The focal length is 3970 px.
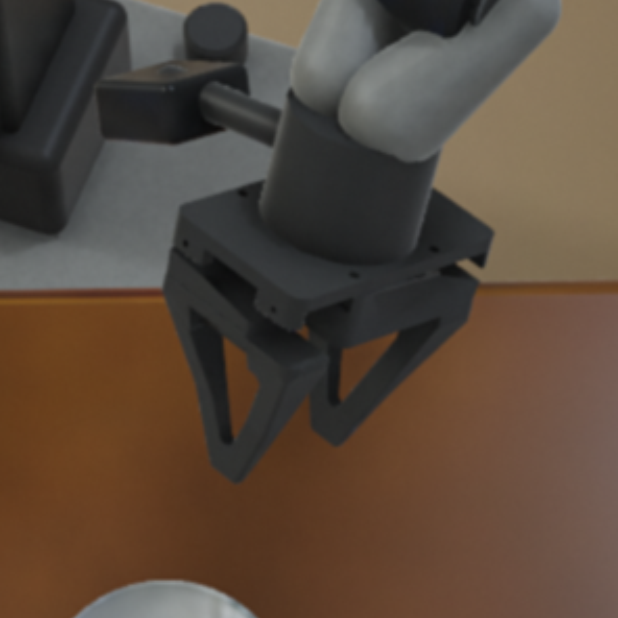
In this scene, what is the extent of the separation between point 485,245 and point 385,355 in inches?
2.28

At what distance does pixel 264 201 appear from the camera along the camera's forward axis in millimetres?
1381

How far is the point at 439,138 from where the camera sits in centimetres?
134.8

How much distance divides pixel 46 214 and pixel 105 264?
48 millimetres

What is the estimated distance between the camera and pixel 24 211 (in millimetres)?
2388

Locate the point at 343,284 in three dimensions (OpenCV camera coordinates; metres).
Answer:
(0.012, -0.008, 1.356)

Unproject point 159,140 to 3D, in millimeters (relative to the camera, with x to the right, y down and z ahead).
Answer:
(-53, -60, 1417)

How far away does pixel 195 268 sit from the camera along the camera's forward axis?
54.33 inches

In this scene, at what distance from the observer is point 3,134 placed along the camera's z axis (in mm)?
2344

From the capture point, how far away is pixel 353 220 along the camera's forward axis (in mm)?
1359

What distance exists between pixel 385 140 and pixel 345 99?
0.068ft

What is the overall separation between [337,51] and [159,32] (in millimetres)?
1136

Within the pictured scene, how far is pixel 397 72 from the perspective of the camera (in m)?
1.340

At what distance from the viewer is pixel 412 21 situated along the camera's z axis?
134.8 cm

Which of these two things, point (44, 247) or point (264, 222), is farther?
point (44, 247)

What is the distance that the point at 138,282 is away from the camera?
239.2cm

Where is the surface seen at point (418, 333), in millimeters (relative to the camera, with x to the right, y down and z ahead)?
(39, 9, 1416)

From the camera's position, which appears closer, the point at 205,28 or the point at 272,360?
the point at 272,360

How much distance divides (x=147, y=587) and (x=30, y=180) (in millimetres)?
842

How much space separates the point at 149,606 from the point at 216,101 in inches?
9.20
